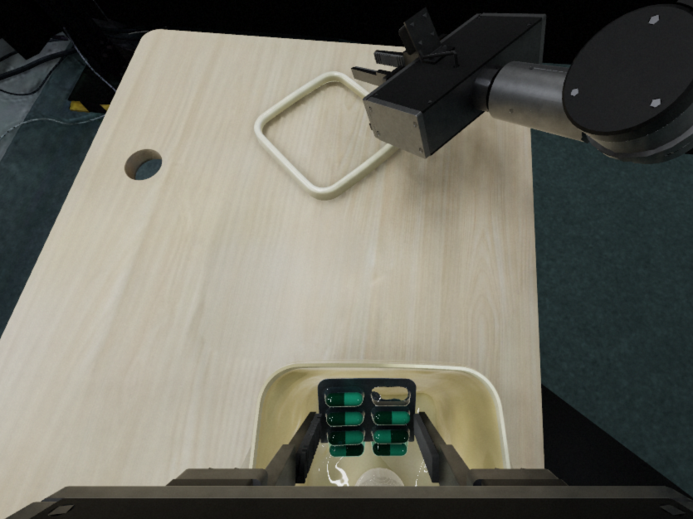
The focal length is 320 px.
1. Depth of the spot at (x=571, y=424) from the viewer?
0.549 metres.
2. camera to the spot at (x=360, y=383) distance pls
0.180 metres.
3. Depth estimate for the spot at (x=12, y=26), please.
1.187 metres.
